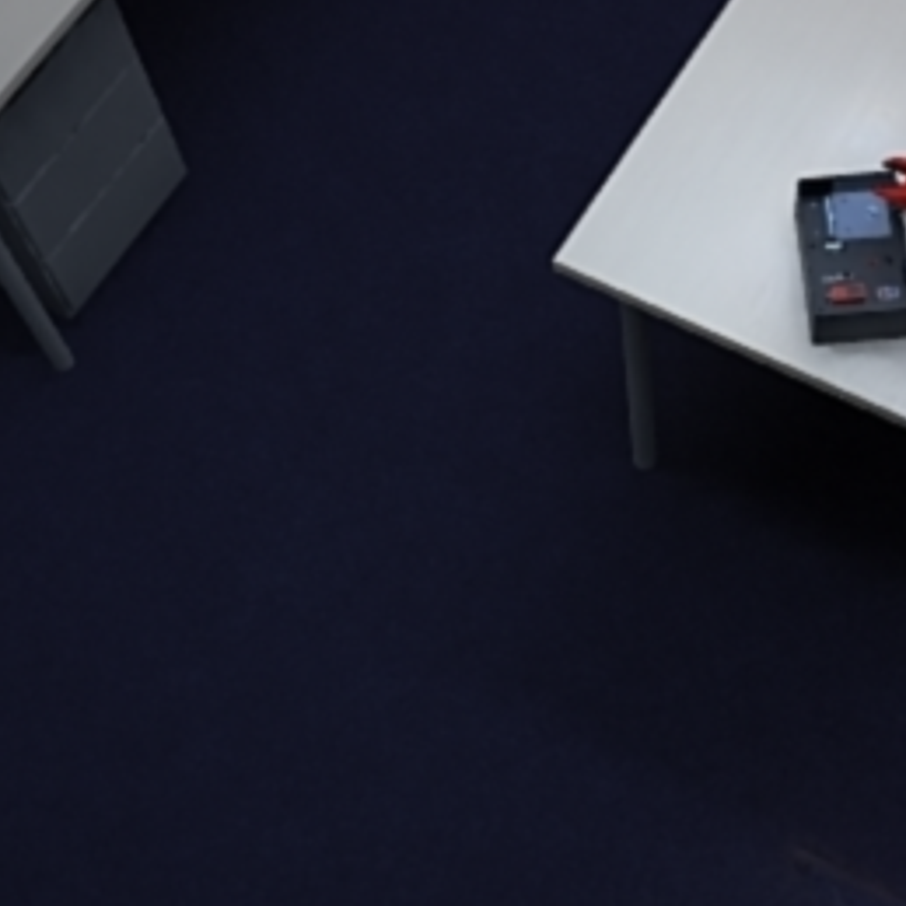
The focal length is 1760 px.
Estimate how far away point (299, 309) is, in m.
3.687
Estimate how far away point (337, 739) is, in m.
3.280
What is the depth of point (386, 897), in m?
3.148
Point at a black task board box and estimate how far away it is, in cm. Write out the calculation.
Location: (865, 278)
Edge pixels: (852, 175), (873, 338)
Apparent size = √((873 − 852)² + (338 − 175)²) = 164 px
Physical size ≈ 26.7 cm
Depth = focal length × physical size / apparent size = 1760 × 26.7 / 164 = 286.5 cm
